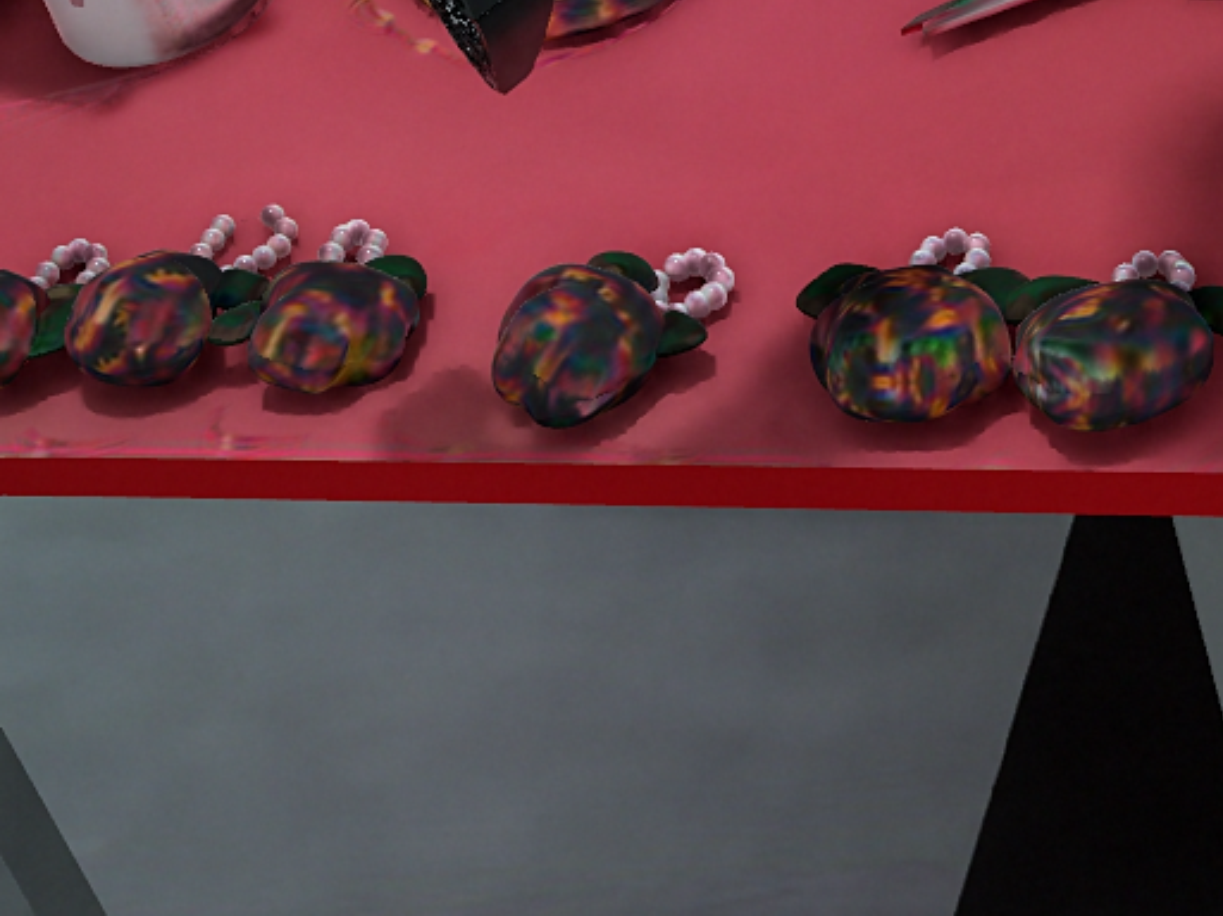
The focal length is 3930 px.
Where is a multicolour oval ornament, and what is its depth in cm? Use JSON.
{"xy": [904, 351], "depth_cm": 116.3}
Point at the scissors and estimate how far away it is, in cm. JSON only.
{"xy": [947, 13], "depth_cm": 131.1}
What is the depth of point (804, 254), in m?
1.25
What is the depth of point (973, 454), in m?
1.16
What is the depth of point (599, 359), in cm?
120.2
